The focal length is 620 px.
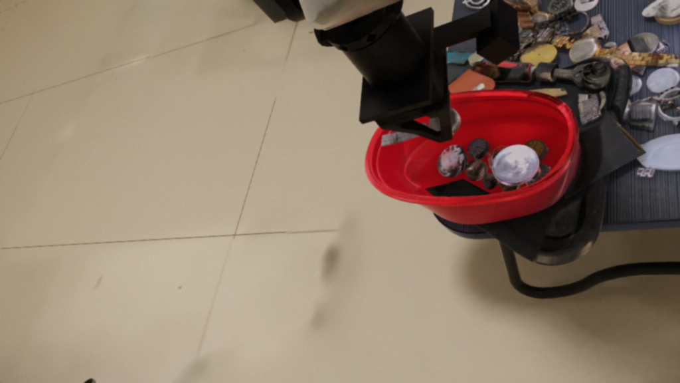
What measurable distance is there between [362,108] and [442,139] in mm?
102

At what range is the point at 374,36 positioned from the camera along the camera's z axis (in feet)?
1.561

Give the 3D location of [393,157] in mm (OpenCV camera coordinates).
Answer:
(60, -38, 704)

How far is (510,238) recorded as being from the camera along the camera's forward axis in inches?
23.99

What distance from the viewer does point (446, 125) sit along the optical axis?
567 mm

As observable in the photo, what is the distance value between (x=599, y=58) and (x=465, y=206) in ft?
0.719

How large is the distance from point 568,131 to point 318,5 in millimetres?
375

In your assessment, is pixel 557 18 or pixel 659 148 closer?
pixel 659 148

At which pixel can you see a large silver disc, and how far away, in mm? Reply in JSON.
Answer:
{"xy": [522, 169], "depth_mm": 605}

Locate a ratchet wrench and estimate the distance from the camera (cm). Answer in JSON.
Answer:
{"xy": [520, 73], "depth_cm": 67.6}

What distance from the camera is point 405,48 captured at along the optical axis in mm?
498

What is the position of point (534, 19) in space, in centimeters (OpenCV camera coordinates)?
(22.8, -20.1, 73.2)

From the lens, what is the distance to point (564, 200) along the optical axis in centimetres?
60.1

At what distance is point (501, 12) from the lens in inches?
19.06

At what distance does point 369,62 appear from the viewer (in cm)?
49.7

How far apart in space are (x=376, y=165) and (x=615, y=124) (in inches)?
9.55

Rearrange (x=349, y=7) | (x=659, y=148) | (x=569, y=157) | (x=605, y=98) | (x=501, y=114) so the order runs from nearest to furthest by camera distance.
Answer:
1. (x=349, y=7)
2. (x=569, y=157)
3. (x=659, y=148)
4. (x=605, y=98)
5. (x=501, y=114)

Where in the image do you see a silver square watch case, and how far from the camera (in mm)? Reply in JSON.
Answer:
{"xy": [647, 108], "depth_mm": 603}

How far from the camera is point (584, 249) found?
0.569 m

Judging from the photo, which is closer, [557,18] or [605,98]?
[605,98]
